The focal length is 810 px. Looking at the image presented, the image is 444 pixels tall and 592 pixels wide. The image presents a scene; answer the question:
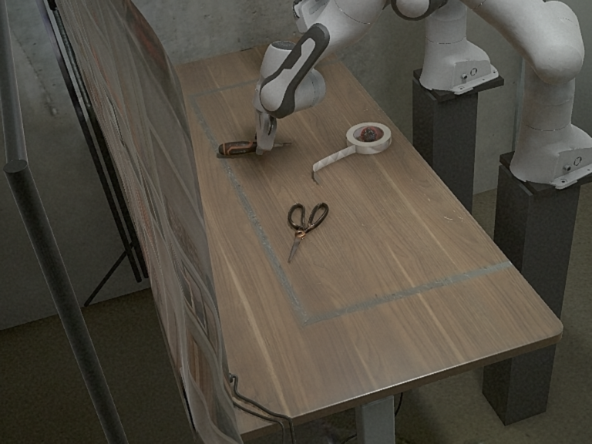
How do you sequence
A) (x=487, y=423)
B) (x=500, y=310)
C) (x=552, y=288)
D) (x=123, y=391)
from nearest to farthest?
(x=500, y=310), (x=552, y=288), (x=487, y=423), (x=123, y=391)

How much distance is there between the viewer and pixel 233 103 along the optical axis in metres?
2.363

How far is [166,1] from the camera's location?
2.471 metres

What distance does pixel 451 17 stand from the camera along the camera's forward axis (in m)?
2.161

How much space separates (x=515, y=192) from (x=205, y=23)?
1.154m

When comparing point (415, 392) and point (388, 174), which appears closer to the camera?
point (388, 174)

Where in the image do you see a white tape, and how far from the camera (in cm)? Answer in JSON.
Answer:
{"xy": [369, 146], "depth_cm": 207.5}

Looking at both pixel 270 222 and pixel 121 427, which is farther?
pixel 270 222

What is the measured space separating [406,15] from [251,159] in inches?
24.66

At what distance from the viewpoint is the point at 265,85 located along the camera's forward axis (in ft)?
6.167

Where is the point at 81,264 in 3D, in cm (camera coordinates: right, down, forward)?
(-77.6, 15.5, 291.4)

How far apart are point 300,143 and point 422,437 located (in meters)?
0.970

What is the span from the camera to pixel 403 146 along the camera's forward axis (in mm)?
2102

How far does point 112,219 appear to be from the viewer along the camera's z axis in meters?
2.848

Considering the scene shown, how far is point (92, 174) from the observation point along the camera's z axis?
2.724m

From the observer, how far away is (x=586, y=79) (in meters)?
3.149

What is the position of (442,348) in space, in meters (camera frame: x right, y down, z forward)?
(0.281, 0.242, 1.546)

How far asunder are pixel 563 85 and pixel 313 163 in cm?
64.0
